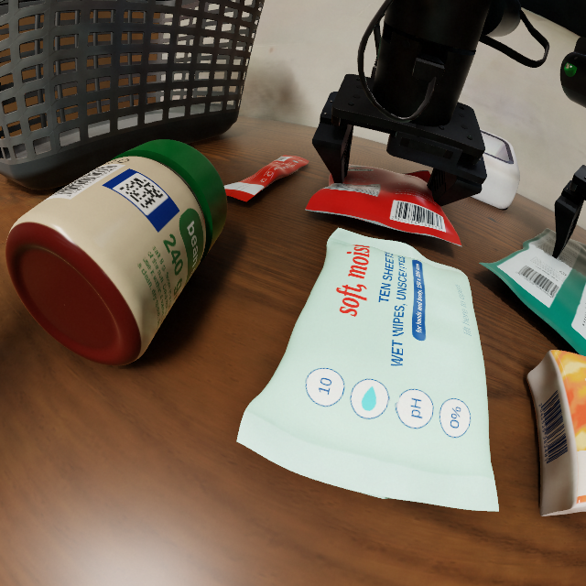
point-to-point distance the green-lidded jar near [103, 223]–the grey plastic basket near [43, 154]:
235 millimetres
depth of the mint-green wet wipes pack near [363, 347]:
97 millimetres
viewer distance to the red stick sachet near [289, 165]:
293 millimetres
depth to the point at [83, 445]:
76 millimetres
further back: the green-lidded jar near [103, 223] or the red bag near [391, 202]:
the red bag
